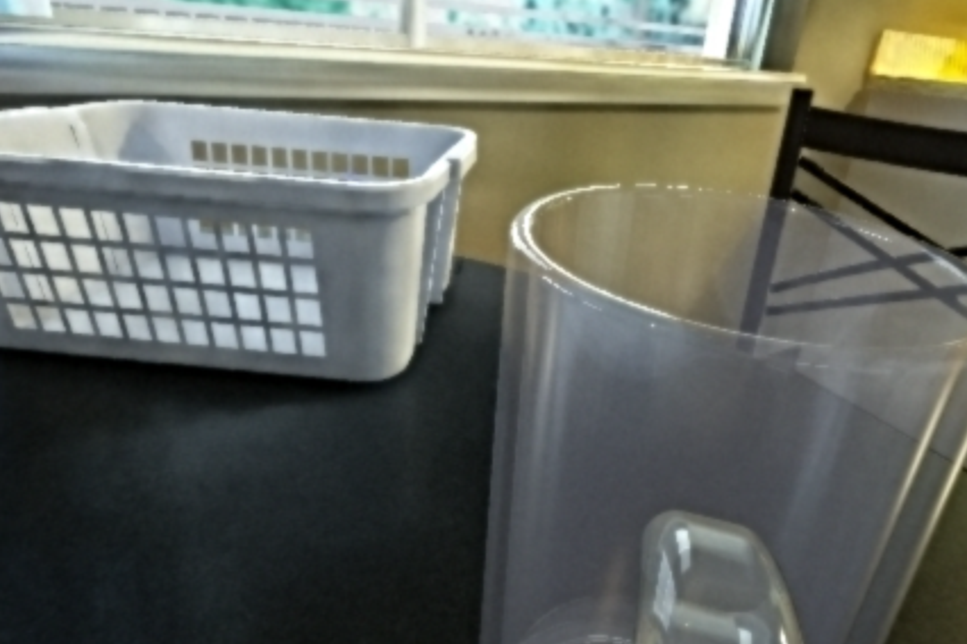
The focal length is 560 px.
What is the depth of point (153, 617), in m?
0.184
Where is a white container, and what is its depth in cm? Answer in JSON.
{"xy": [87, 257], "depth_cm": 38.6}
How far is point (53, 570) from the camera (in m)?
0.197
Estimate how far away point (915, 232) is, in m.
0.714
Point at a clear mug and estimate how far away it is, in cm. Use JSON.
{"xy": [634, 490], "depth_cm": 7.3}
